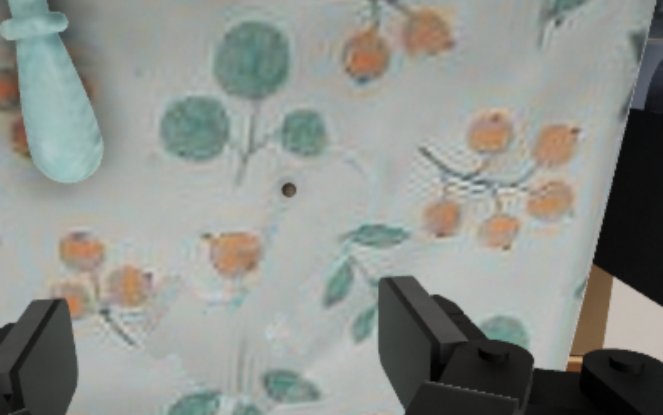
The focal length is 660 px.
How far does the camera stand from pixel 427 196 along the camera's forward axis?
32.4 centimetres

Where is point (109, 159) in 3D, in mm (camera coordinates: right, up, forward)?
(-103, 22, 296)

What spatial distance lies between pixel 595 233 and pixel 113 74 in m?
0.242

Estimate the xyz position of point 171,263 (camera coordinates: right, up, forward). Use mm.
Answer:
(-79, -27, 313)

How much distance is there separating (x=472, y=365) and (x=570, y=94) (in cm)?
24.5

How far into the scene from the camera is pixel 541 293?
34.7cm

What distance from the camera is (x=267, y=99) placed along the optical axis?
0.988 ft

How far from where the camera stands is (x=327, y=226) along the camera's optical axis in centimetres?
32.0

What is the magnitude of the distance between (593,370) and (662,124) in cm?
54.2

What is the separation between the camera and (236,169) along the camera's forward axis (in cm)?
30.7

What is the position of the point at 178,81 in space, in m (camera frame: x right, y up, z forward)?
(-0.069, 0.056, 0.293)

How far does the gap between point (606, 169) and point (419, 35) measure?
0.112 metres

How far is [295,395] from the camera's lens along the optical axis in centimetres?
34.1

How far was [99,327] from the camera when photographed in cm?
31.5

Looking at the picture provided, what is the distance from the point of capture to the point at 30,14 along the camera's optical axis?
25.4cm

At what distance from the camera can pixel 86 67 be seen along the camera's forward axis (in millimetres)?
285

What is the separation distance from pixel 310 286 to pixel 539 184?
0.120 m

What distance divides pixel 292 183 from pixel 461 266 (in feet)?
0.312
